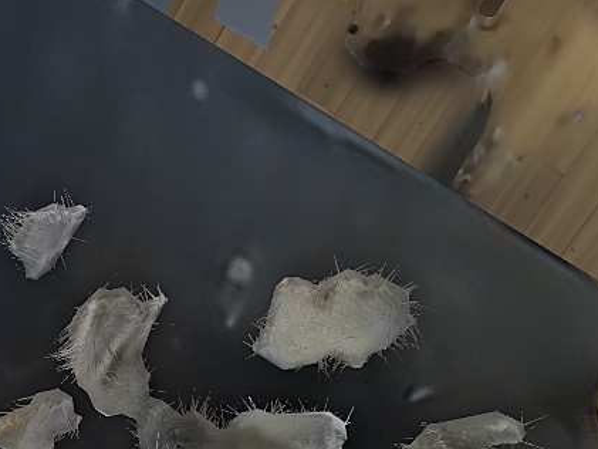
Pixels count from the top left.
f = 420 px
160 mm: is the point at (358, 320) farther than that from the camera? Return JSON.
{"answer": false}
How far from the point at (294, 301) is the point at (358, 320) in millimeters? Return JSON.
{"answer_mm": 18}
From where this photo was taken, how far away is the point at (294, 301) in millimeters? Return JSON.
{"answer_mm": 118}
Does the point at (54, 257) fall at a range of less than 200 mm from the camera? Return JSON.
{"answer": true}
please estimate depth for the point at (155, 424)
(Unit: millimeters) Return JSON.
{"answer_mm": 111}
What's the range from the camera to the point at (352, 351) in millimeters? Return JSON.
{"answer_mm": 120}
